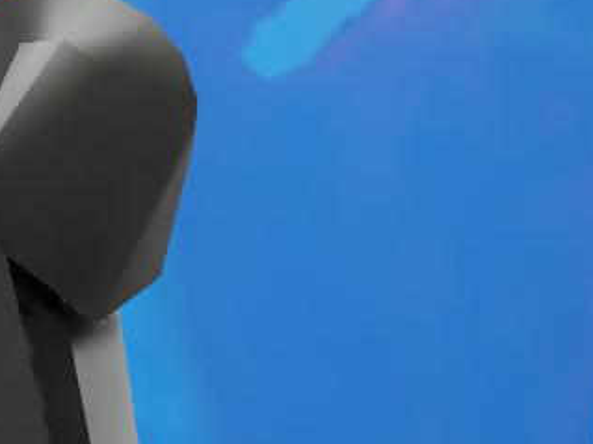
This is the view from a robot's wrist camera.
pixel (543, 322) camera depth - 15.7 cm
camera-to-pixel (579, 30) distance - 17.2 cm
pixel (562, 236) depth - 16.1 cm
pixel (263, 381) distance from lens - 14.2 cm
